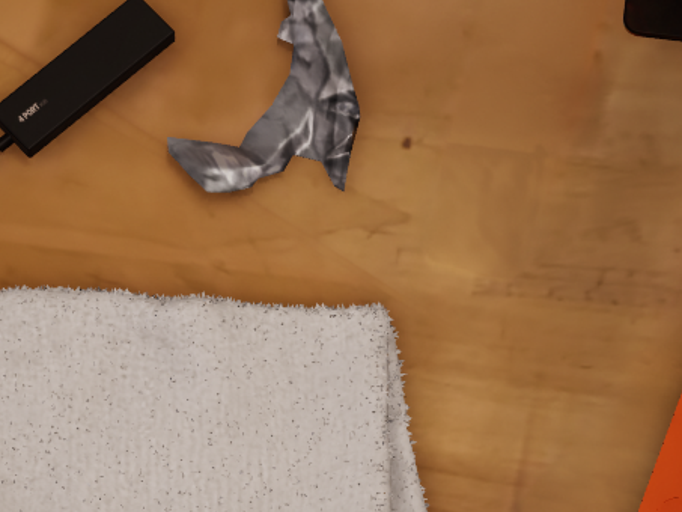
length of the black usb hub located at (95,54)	0.09 m
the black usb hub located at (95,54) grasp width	0.03 m
